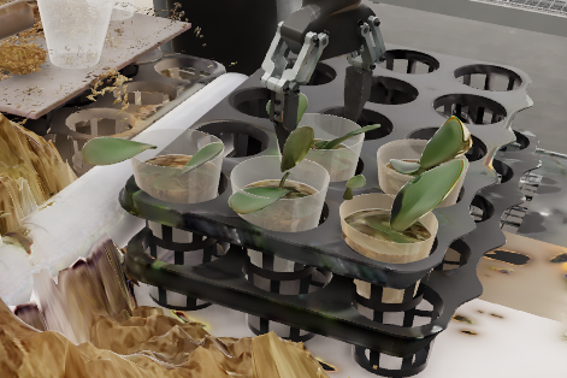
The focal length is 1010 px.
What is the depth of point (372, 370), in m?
0.745
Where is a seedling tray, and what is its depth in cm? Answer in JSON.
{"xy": [200, 283], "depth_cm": 76.2}
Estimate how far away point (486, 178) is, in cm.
86.9
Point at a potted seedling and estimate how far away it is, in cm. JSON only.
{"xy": [176, 172], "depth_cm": 78.9}
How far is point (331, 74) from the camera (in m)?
1.077
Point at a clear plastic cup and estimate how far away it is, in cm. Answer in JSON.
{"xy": [78, 6], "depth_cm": 95.5}
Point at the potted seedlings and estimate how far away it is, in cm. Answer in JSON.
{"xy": [405, 228], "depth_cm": 76.1}
